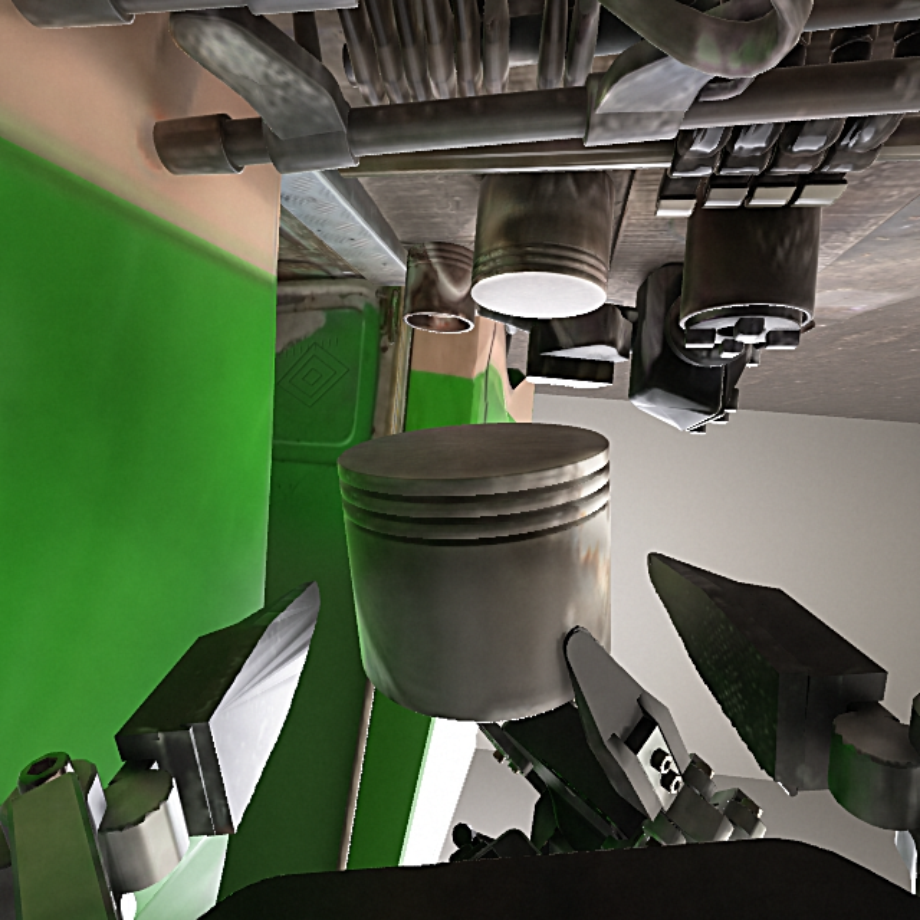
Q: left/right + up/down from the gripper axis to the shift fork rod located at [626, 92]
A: right: 4.2 centimetres; up: 13.0 centimetres
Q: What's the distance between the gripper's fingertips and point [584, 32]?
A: 16.4 centimetres
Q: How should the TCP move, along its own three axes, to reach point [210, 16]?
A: left: 7.1 centimetres; up: 14.4 centimetres; forward: 2.5 centimetres
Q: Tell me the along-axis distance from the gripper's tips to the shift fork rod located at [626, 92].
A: 3.2 centimetres
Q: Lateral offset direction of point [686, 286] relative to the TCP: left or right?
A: right
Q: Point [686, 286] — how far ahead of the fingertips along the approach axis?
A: 16.1 centimetres
